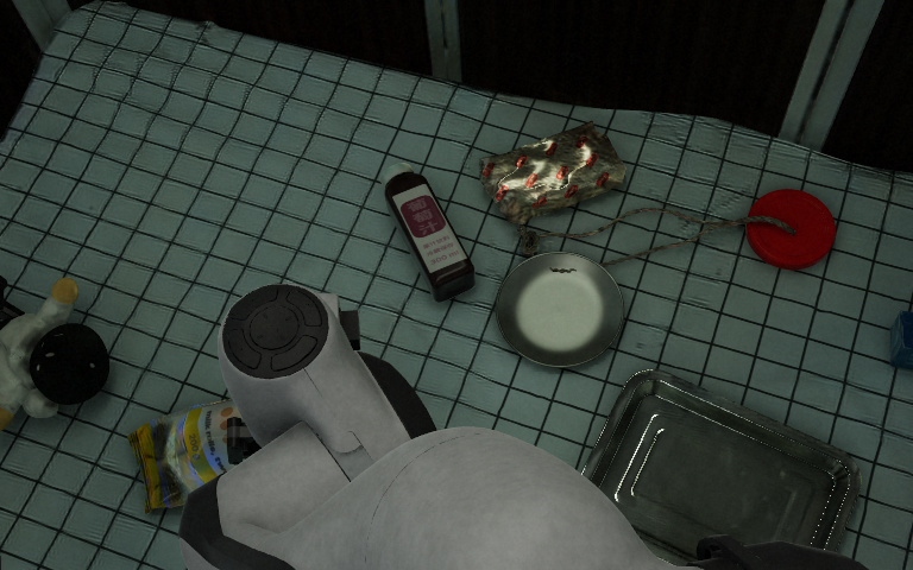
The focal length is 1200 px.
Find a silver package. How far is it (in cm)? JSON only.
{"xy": [533, 191], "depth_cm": 130.1}
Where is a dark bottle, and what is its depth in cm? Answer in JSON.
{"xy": [429, 217], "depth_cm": 127.5}
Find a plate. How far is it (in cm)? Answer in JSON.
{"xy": [592, 304], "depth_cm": 127.3}
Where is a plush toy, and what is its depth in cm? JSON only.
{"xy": [57, 363], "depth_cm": 118.2}
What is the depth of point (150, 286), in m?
1.311
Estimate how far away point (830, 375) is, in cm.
122.5
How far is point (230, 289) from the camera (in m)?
1.302
